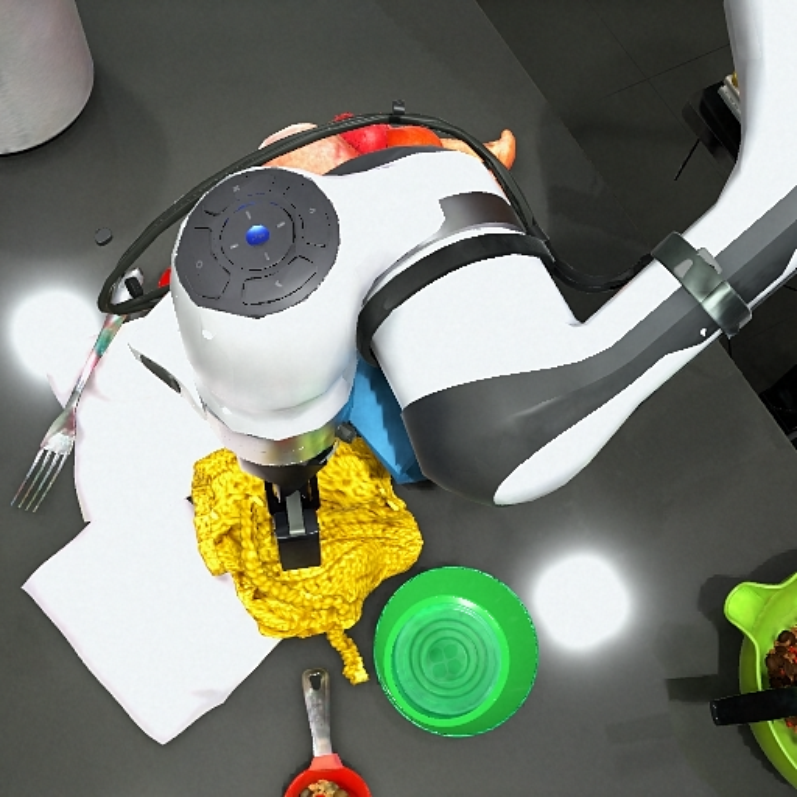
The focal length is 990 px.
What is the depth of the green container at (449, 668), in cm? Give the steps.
Physical size ≈ 12.0 cm
Edges: (456, 566), (456, 736)
Size in pixels = 736 − 566 = 170 px
Depth = focal length × physical size / size in pixels = 990 × 12.0 / 170 = 69.9 cm
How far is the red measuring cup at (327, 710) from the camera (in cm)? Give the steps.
Physical size ≈ 7.6 cm
Edges: (327, 671), (327, 781)
Size in pixels = 781 − 671 = 110 px
Depth = focal length × physical size / size in pixels = 990 × 7.6 / 110 = 68.4 cm
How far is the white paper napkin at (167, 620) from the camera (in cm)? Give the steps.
Physical size ≈ 17.0 cm
Edges: (88, 523), (228, 694)
Size in pixels = √((228 − 88)² + (694 − 523)²) = 221 px
Depth = focal length × physical size / size in pixels = 990 × 17.0 / 221 = 76.2 cm
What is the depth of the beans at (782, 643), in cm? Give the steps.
Physical size ≈ 2.7 cm
Edges: (782, 630), (782, 665)
Size in pixels = 665 − 630 = 35 px
Depth = focal length × physical size / size in pixels = 990 × 2.7 / 35 = 76.4 cm
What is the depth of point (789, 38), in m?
0.39
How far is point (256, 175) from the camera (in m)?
0.42
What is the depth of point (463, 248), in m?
0.45
